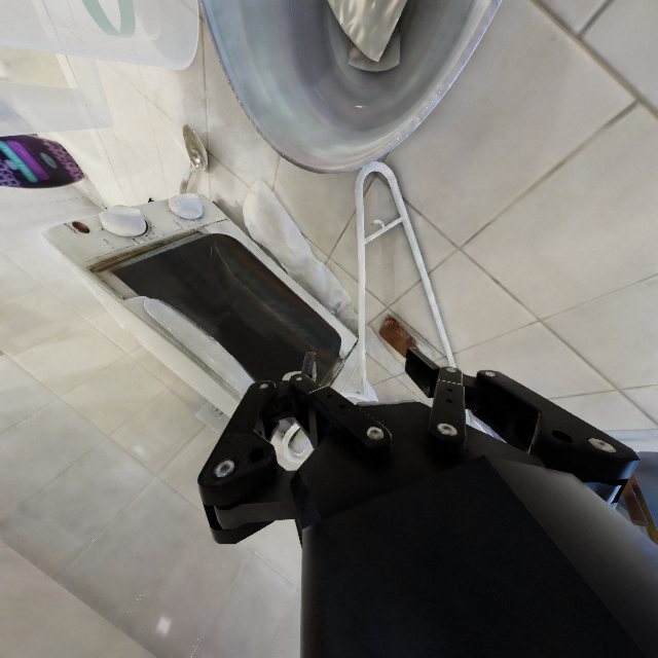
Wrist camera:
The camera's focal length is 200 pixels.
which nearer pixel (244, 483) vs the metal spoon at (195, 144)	pixel (244, 483)
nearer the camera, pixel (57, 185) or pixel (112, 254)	pixel (112, 254)
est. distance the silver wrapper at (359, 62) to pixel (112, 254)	11.4 inches
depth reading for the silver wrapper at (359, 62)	5.9 inches
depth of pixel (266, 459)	2.6 inches
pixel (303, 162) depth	6.0 inches
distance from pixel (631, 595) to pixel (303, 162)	8.2 inches
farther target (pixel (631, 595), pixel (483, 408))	pixel (483, 408)
